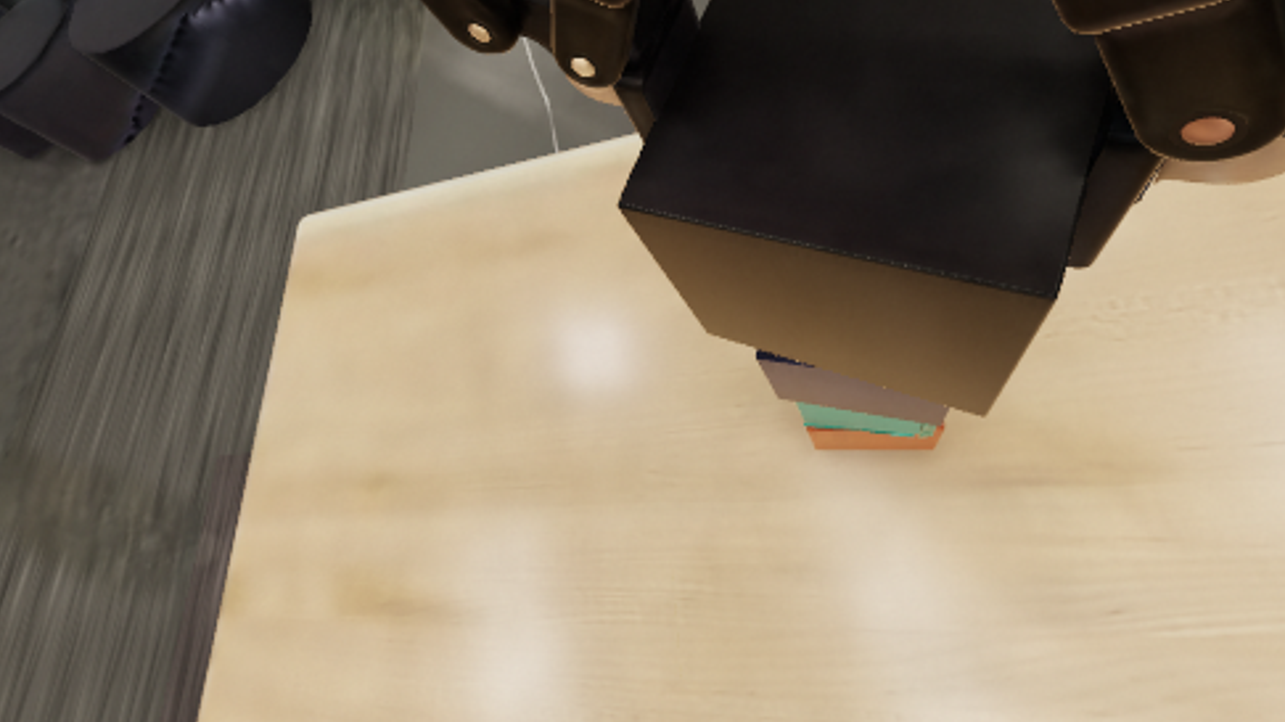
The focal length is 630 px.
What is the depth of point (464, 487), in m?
0.355
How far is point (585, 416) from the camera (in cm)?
34.4
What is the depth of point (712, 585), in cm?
29.0
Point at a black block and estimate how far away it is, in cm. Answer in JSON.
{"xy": [887, 70], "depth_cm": 10.1}
